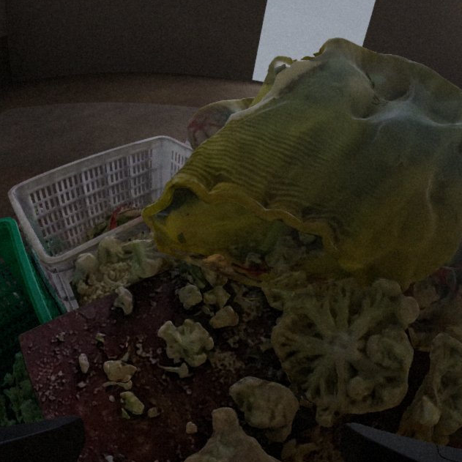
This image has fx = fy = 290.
Operator: Can you tell me the distance from the gripper's fingers to the yellow mesh sack at (357, 171)? (in centimetres) Tell me briefly.
Robot: approx 30.2 cm
Operator: Does the spot at (112, 282) appear on the left or right relative to the tool tip? Tell me briefly.
Robot: Left, that's it.
Operator: The spot at (112, 282): how far in front of the fingers, along the direction the hand points? (in centimetres) Tell me briefly.
Robot: About 34.8 cm.
